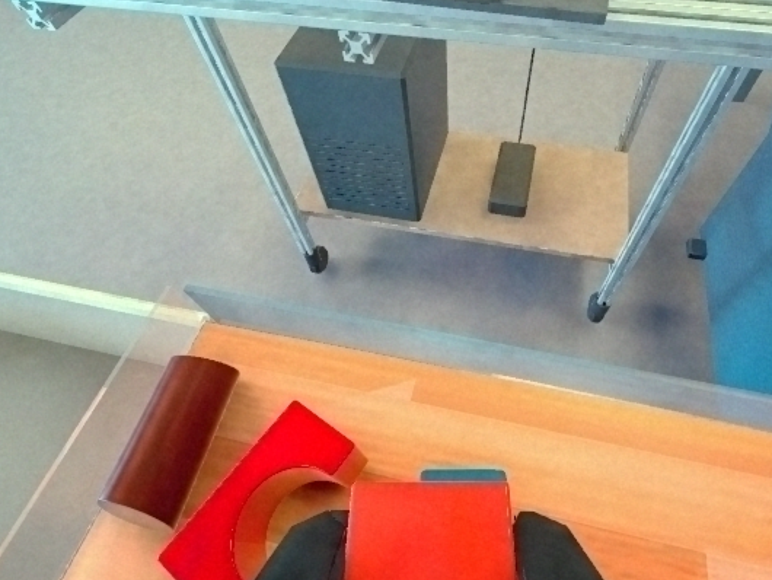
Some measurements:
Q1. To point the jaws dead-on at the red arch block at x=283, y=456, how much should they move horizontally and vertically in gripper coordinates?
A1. Shift 5.2 centimeters left and 1.6 centimeters down.

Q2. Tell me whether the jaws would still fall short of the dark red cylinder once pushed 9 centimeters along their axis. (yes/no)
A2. no

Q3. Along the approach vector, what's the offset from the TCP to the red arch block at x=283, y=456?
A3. 5.7 centimeters.

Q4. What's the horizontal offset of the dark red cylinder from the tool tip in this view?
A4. Probably 10.0 centimeters left.

